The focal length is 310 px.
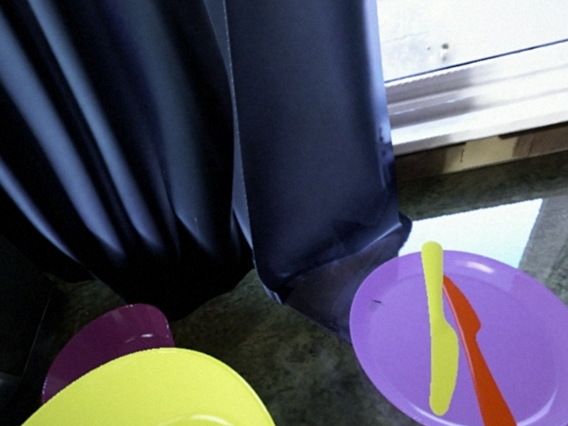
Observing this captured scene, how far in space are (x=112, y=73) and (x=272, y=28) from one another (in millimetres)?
170

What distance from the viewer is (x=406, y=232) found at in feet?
1.303

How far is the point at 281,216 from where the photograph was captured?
0.324m

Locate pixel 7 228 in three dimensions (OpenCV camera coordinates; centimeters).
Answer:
(-39.4, 2.4, 45.6)

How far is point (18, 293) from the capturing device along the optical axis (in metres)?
0.369

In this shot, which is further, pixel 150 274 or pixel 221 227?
pixel 150 274

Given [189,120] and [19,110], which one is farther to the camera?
[19,110]

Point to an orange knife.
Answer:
(487, 395)

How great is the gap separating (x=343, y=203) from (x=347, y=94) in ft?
0.345

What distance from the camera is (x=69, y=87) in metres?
0.342

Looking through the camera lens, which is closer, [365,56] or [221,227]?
[365,56]

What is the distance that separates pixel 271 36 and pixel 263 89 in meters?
0.041

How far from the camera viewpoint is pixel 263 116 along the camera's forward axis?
0.293m

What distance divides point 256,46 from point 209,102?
0.233ft

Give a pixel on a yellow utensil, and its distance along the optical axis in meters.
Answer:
(440, 375), 0.247 meters

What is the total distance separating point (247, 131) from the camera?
0.301m

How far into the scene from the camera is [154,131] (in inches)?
15.35

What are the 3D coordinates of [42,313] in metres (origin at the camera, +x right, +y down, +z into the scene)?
(-0.301, 0.127, 0.392)

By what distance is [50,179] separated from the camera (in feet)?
1.427
